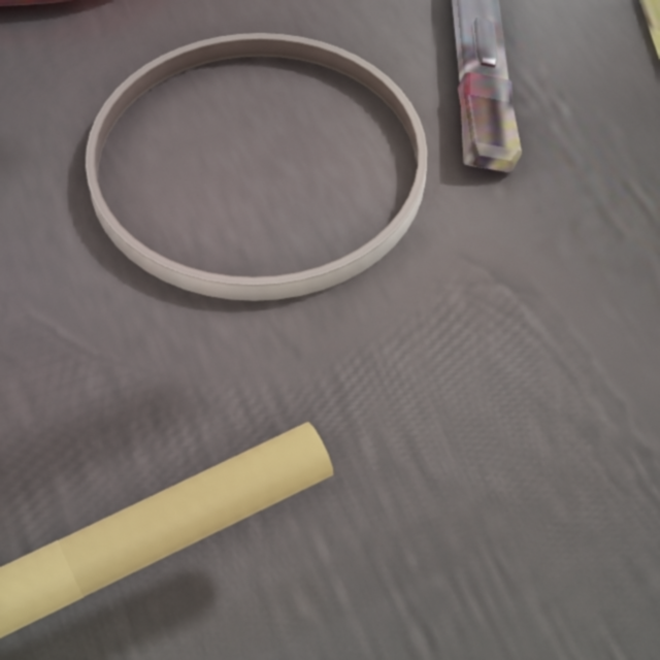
| the craft knife located at [477, 70] vs pixel [188, 539] farther | The craft knife located at [477, 70]. |
| line length the thin white ring located at [342, 65] to the craft knife located at [477, 70] | 3.5 centimeters. |
| depth diff pixel [468, 97] - pixel [318, 461] | 9.2 centimeters. |
| distance from camera to the thin white ring located at [342, 65] | 35.0 centimeters. |
| farthest of pixel [491, 163] and pixel [234, 484] | Pixel [491, 163]. |
| depth to pixel [76, 598] | 23.6 centimeters. |
| viewer distance to pixel [188, 45] | 34.9 centimeters. |
| pixel [188, 45] to pixel [318, 461] straight line | 14.7 centimeters. |
